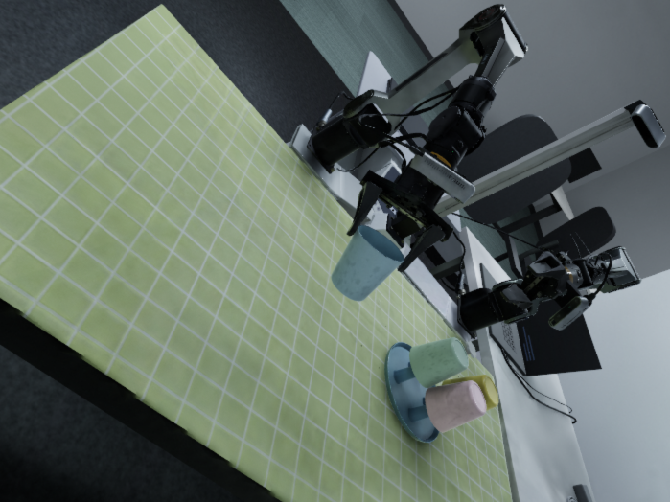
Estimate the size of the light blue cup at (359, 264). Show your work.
Physical size ~ 10.3 cm
Opposite edges: (336, 288), (387, 237)
Size in pixels = sqrt((387 - 336)**2 + (288 - 237)**2) = 72 px
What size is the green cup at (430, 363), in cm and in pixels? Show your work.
Physical size ~ 10.0 cm
Opposite edges: (412, 369), (465, 352)
Size in pixels = sqrt((465 - 412)**2 + (369 - 352)**2) = 56 px
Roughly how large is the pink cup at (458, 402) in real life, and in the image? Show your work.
Physical size ~ 10.1 cm
Opposite edges: (427, 413), (482, 394)
Size in pixels = sqrt((482 - 427)**2 + (413 - 394)**2) = 58 px
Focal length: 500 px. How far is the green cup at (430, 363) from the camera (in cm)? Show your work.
Depth = focal length * physical size / size in pixels = 500 * 10.0 / 56 = 89.3 cm
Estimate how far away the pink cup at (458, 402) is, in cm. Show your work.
Depth = focal length * physical size / size in pixels = 500 * 10.1 / 58 = 87.1 cm
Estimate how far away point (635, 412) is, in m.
1.930
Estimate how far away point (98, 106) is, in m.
0.647
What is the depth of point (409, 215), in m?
0.686
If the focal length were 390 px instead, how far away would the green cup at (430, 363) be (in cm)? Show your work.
Depth = focal length * physical size / size in pixels = 390 * 10.0 / 56 = 69.6 cm
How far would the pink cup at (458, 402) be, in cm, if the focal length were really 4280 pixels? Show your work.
Depth = focal length * physical size / size in pixels = 4280 * 10.1 / 58 = 745.3 cm
